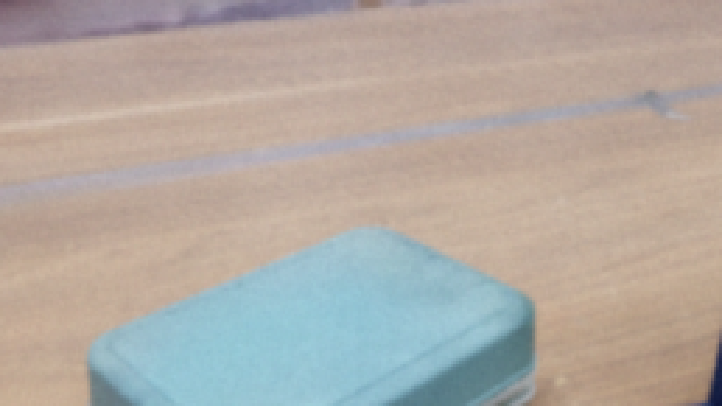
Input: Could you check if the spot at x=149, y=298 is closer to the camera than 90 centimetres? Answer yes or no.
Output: yes
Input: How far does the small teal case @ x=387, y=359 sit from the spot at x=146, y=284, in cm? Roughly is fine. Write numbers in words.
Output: sixteen centimetres
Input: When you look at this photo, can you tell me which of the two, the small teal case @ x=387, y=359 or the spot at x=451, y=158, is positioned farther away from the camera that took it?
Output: the spot at x=451, y=158
